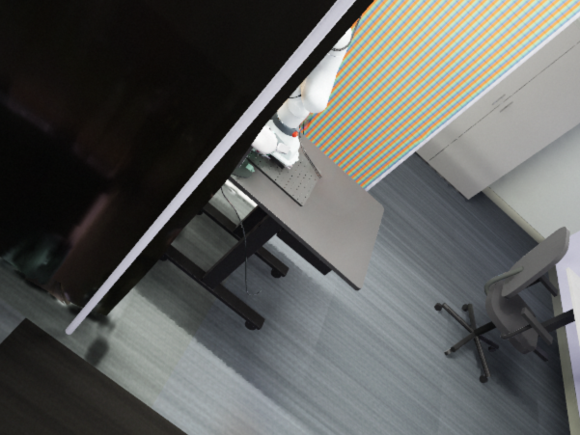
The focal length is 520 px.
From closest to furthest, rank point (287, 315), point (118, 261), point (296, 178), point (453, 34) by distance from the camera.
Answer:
1. point (118, 261)
2. point (296, 178)
3. point (453, 34)
4. point (287, 315)

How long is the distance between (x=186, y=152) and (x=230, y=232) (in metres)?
1.421

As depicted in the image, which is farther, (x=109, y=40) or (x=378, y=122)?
(x=378, y=122)

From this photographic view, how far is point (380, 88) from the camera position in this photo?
2843 millimetres

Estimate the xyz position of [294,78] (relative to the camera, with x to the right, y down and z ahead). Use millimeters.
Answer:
(13, -377, 1387)

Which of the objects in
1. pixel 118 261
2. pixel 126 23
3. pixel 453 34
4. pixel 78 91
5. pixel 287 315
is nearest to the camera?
pixel 126 23

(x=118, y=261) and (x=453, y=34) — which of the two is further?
(x=453, y=34)

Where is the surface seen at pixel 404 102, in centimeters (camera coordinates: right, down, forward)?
(64.0, -64.0, 284.6)

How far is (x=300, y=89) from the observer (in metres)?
2.115

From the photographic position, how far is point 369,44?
2725 mm

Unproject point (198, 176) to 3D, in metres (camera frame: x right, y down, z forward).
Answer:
(-0.265, -0.121, 1.493)

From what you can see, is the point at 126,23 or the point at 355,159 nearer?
the point at 126,23

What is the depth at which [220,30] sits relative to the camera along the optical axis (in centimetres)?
132.3

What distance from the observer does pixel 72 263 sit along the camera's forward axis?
6.936ft

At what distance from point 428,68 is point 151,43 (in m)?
1.742

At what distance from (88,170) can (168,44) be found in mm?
600

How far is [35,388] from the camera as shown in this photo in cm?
205.0

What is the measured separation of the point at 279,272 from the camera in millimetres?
3061

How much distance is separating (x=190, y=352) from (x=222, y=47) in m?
1.644

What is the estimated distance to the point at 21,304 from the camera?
7.159ft

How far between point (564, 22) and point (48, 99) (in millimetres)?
2248

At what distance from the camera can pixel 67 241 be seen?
202.5 cm

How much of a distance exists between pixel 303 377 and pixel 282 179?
1.208 metres
